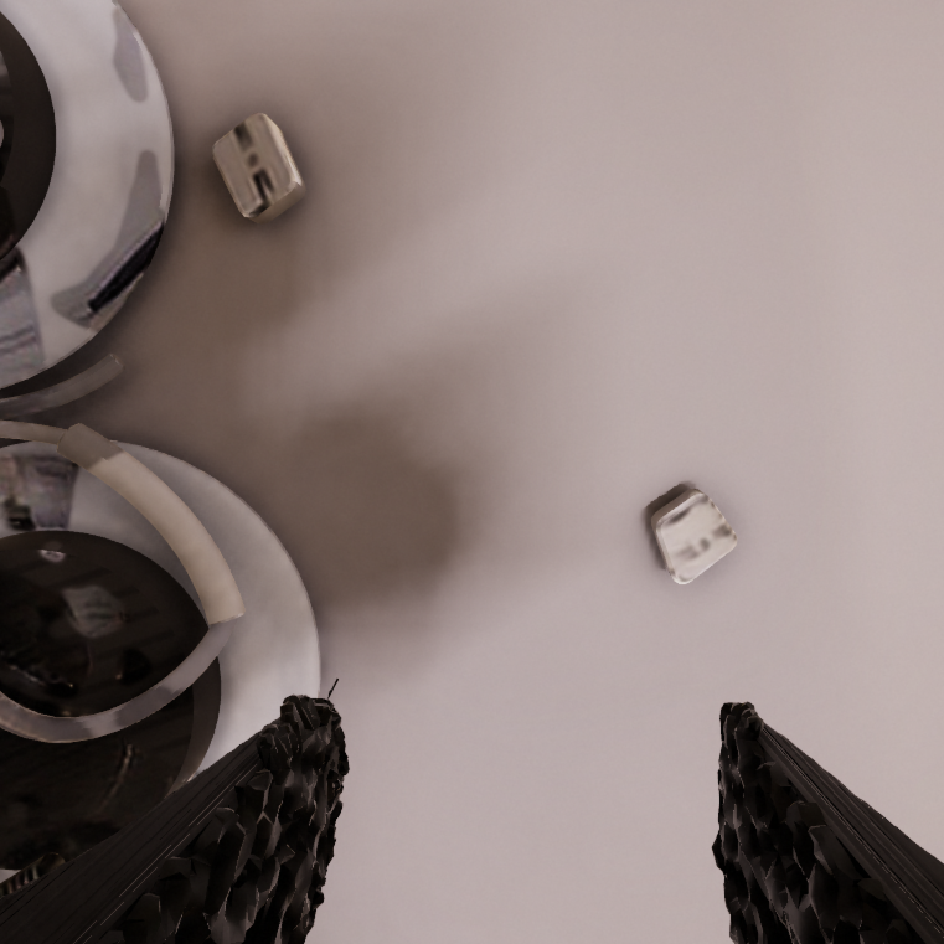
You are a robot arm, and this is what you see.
Operator: How far does the small grey block seen at <689, 522> lie from the point of view of this shot? A rough figure will do. Write numbers in words.
Robot: nineteen centimetres
Operator: How far do I need to slide sideways to line up with the small grey block seen at <689, 522>? A rough figure will do. Write numbers in words.
Robot: four centimetres right
Operator: how should u move the fingers to reach the surface at <437, 104> (side, height, depth)
A rough figure will do. Write numbers in words.
Robot: three centimetres left, eight centimetres up and thirteen centimetres forward
